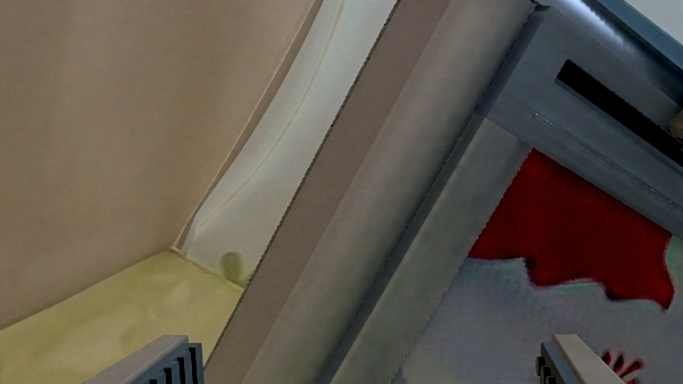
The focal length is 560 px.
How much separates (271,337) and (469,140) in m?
0.082

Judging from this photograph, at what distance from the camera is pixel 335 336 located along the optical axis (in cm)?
15.5

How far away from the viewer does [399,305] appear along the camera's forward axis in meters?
0.149

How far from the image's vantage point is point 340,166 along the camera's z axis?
18.6 centimetres

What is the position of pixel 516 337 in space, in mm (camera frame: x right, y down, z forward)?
(54, 45, 162)

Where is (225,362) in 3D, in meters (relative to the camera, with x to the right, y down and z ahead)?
(-0.042, 0.065, 0.216)

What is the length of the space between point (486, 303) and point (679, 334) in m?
0.077

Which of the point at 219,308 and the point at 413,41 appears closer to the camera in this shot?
the point at 413,41

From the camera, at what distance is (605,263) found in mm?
159

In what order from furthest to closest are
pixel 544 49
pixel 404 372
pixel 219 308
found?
pixel 219 308 → pixel 404 372 → pixel 544 49

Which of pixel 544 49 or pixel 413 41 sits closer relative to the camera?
pixel 544 49

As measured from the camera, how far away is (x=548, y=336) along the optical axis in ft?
0.538

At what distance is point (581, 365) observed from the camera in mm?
74

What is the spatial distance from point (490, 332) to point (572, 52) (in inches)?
3.24

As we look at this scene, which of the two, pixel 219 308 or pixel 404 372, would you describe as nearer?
pixel 404 372

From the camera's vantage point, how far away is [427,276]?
0.148 metres

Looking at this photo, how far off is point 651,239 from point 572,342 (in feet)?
0.318

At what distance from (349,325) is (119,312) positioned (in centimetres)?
31.4

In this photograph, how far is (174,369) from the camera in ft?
0.283

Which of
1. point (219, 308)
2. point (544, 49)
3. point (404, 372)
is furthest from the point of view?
point (219, 308)

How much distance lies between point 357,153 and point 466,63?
0.048 metres

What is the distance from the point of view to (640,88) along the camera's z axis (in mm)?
141

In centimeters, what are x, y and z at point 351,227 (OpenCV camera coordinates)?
(0.3, 1.0, 15.1)
